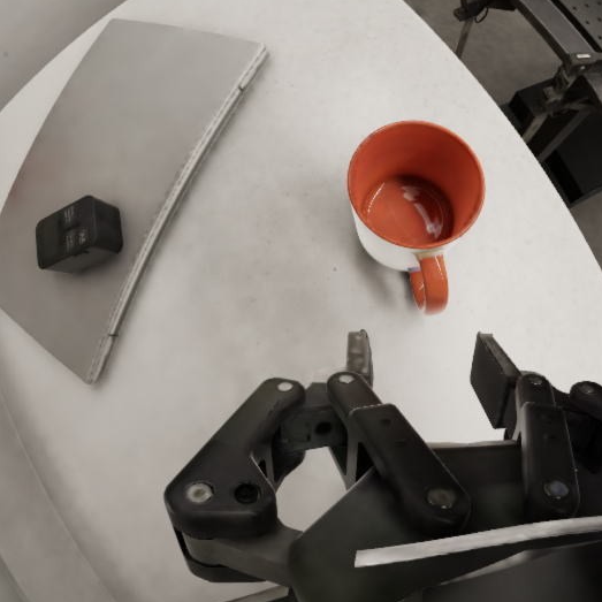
**Estimate how far the white mug seen at x=435, y=170 lies from the silver laptop seen at x=166, y=81 in the physical scene.**
0.27 meters

**Tell me: the white mug seen at x=435, y=170 or point x=432, y=251, which is nearer the camera?**
Point x=432, y=251

**Work out how far the black block seen at x=100, y=234 is from the camera's viewpoint.**
0.31 meters

**which one is more distant point x=88, y=526 or point x=394, y=410**
Point x=88, y=526

